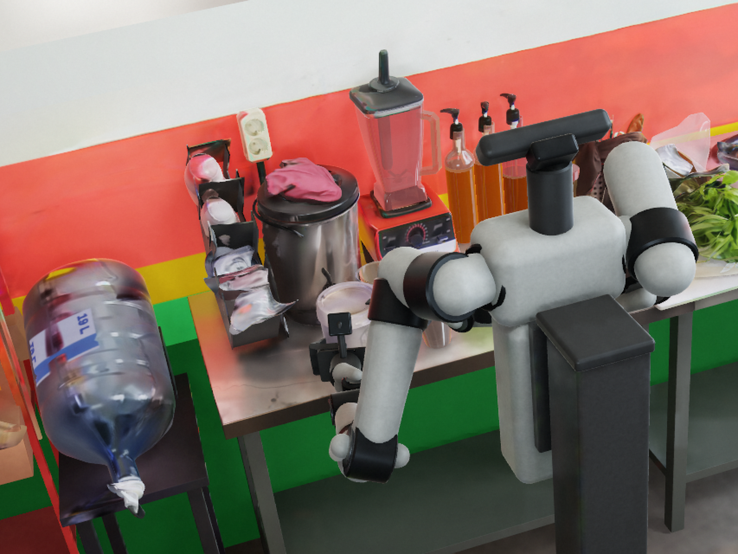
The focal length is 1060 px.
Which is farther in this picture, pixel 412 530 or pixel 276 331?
pixel 412 530

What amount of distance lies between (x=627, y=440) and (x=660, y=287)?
0.680 feet

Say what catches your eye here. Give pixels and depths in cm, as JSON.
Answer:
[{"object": "pink cloth", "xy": [304, 173], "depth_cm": 219.9}, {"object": "translucent plastic bag", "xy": [670, 141], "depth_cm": 249.5}, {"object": "blender jug", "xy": [388, 158], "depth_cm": 224.8}]

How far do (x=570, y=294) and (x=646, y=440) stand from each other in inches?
8.57

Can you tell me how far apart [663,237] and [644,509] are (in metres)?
0.38

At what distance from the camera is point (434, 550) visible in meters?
2.52

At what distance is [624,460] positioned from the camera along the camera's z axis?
1.44m

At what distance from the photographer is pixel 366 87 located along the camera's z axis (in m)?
2.23

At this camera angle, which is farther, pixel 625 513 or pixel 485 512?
pixel 485 512

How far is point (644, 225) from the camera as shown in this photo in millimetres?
1452

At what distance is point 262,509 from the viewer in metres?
2.31

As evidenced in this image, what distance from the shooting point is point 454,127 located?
7.790ft

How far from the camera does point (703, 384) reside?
115.24 inches

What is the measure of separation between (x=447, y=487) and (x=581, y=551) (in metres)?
1.21

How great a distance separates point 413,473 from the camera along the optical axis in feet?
9.04

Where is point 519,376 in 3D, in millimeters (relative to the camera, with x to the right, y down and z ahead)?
(211, 139, 1499)

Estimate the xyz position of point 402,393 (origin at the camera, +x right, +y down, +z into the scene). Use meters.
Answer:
(0.048, 0.167, 1.524)

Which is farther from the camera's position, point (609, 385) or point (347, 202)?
point (347, 202)
